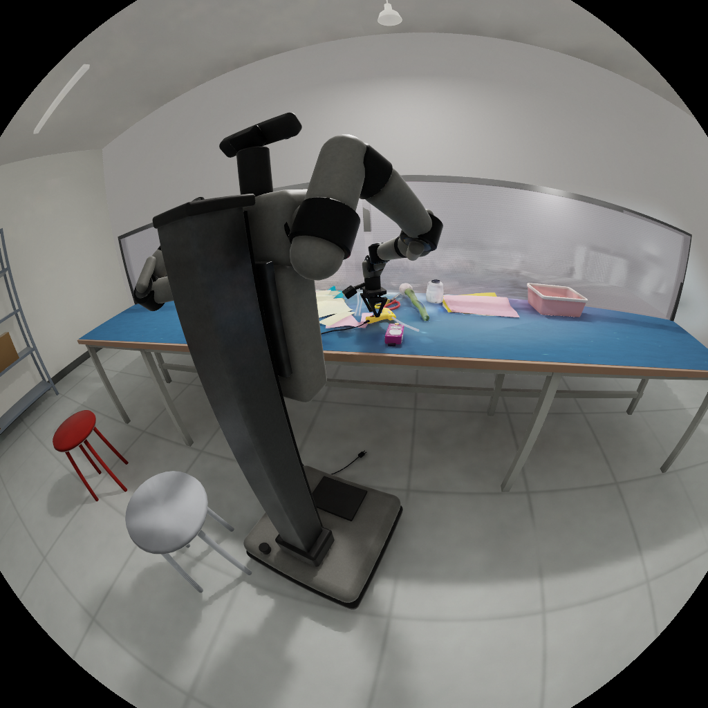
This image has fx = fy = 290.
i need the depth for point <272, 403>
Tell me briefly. Point <272, 403> is at a depth of 51.3 cm.
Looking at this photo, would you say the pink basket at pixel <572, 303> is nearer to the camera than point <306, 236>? No.
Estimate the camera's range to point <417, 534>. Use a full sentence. In this image, the depth of point <417, 534> is roughly 101.7 cm.
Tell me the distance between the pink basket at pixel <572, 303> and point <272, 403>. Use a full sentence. The segment joining the pink basket at pixel <572, 303> and point <272, 403> has a length of 125.2 cm.
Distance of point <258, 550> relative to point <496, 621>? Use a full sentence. Measured point to point, point <496, 621> and point <258, 550> are 91.9 cm apart.
